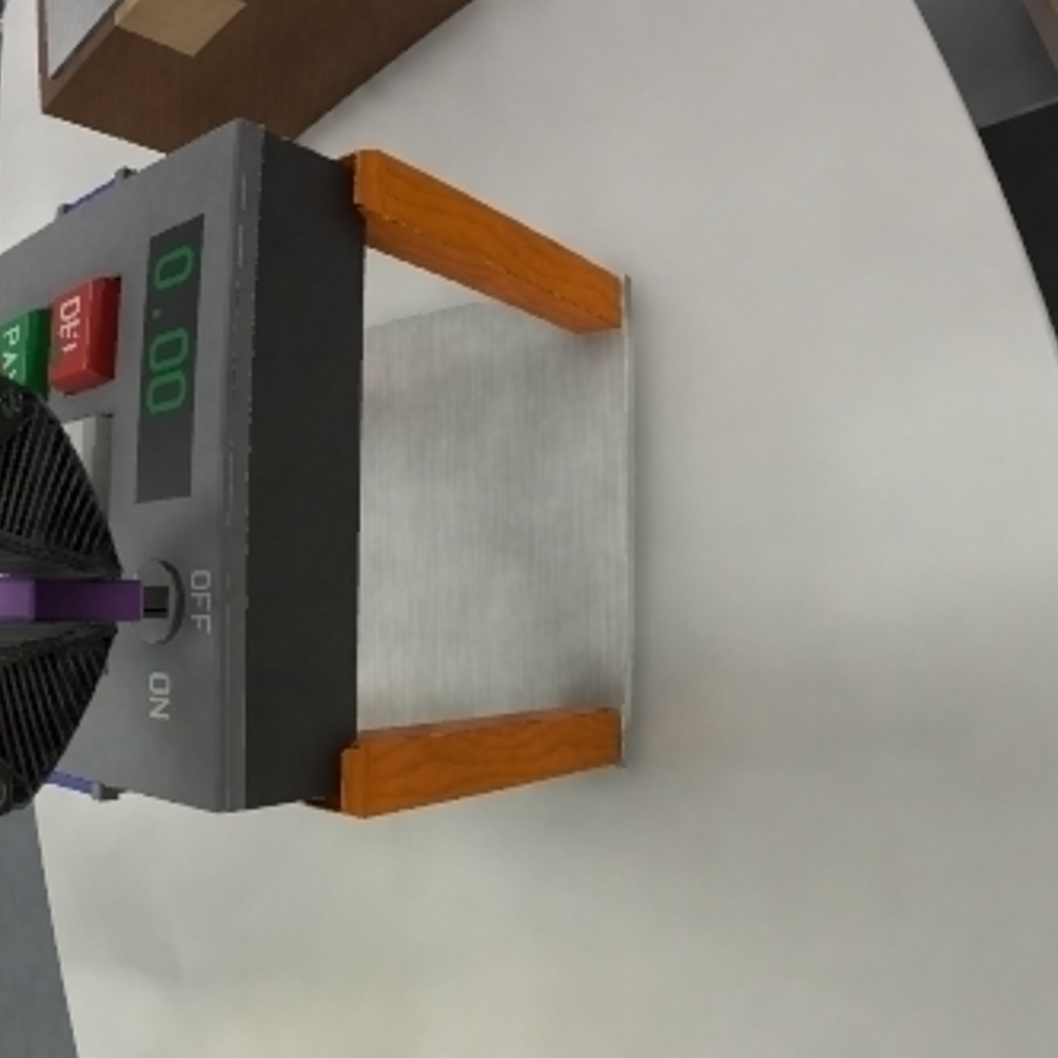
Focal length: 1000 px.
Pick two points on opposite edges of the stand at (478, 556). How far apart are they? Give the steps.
True size ≈ 16.6 cm
Opposite edges: (465, 796), (497, 210)
Size in the image = √((497 − 465)² + (796 − 210)²) = 587 px
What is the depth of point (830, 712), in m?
0.289
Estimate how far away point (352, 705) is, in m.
0.239
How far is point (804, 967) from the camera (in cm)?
29.2
